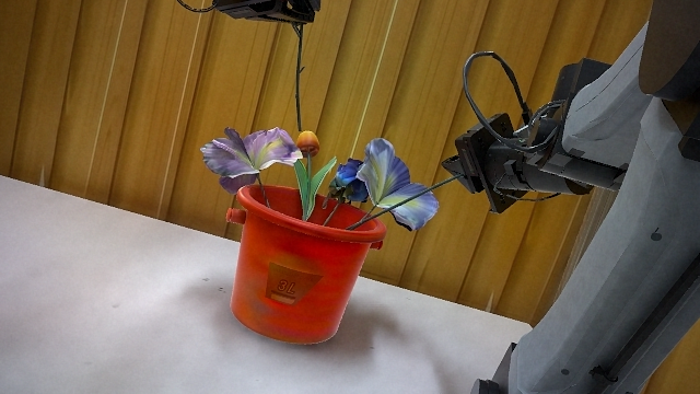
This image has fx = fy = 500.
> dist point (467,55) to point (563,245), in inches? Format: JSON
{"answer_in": 15.7}
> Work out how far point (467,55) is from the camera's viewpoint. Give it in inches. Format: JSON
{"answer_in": 34.9}
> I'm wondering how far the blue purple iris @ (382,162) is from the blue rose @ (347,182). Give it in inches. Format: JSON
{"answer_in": 2.3}
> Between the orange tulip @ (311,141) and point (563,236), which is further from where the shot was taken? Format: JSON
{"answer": "point (563,236)"}
